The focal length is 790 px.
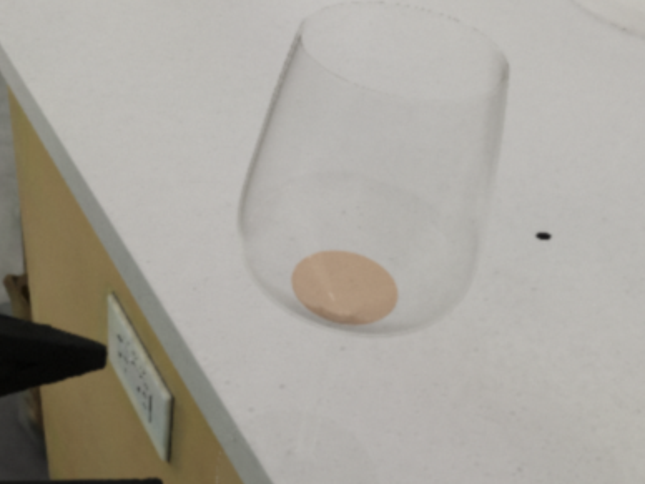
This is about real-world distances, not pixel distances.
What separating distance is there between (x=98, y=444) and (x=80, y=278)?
0.712 feet

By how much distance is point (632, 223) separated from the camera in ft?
1.937

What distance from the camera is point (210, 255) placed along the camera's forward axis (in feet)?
1.605

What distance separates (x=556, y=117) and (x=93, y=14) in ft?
1.404

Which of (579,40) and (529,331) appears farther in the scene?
(579,40)

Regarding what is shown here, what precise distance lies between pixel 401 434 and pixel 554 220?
0.240 metres

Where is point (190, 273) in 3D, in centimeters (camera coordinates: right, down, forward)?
(-8.0, 1.9, 47.4)

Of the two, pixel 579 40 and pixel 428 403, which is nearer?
pixel 428 403

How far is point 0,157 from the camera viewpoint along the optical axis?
2.028 m

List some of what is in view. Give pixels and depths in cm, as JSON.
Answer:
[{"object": "wine glass", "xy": [371, 145], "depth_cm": 21.8}]

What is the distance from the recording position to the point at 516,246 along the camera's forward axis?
1.793 feet

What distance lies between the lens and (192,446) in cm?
54.9

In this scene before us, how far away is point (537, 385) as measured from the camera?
1.480ft

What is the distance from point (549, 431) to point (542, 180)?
0.805 feet

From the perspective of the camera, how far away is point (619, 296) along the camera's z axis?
0.523 metres

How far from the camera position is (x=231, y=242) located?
50.2 centimetres

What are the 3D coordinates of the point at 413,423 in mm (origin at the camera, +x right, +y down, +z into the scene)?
(47, 94, 415)

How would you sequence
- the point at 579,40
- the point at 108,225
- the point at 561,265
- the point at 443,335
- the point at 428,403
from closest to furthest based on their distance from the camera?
the point at 428,403, the point at 443,335, the point at 108,225, the point at 561,265, the point at 579,40
